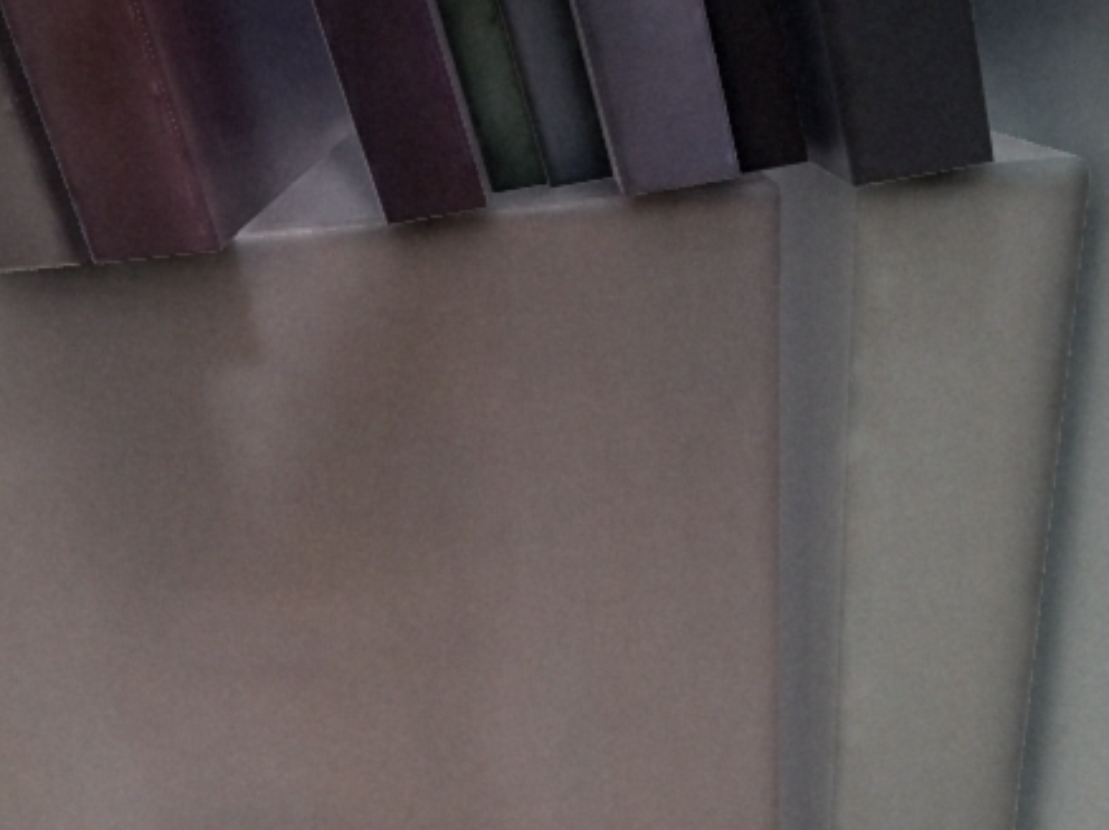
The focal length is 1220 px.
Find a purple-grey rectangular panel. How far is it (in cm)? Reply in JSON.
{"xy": [636, 102], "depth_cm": 13.4}
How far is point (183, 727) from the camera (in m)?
0.173
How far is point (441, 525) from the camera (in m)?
0.158
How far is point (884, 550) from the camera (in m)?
0.151
